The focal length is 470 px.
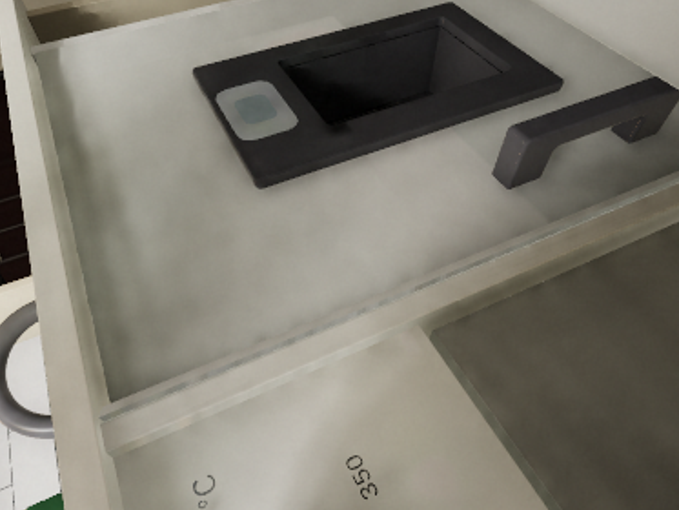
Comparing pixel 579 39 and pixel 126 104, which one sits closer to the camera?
pixel 126 104

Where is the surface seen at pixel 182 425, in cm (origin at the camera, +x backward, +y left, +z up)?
(-14.7, 5.1, -5.6)

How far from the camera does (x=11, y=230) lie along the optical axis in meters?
1.405

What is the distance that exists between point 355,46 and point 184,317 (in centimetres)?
20.8

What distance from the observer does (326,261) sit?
194 millimetres

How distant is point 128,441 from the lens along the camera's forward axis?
0.139 metres

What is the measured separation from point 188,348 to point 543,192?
16.9 cm

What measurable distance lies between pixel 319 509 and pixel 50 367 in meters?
0.100

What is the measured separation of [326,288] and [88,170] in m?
0.138

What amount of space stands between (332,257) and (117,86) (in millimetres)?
181

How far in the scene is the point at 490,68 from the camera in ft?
0.957

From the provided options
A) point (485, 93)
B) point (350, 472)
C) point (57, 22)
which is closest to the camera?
point (350, 472)

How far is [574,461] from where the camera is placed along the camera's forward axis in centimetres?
14.4

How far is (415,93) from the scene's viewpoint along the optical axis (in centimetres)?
35.1

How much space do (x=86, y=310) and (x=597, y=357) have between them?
0.194m

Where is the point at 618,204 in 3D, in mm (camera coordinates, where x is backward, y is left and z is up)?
(-211, -119, 21)

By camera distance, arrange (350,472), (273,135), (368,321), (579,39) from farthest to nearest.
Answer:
(579,39) → (273,135) → (368,321) → (350,472)

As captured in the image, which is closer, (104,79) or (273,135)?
(273,135)

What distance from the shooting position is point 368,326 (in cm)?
16.7

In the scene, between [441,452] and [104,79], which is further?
[104,79]

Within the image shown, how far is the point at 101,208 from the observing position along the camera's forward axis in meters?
0.212

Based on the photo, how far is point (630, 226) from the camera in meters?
0.202

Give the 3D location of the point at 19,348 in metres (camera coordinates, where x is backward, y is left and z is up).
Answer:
(-0.451, 0.323, -0.094)
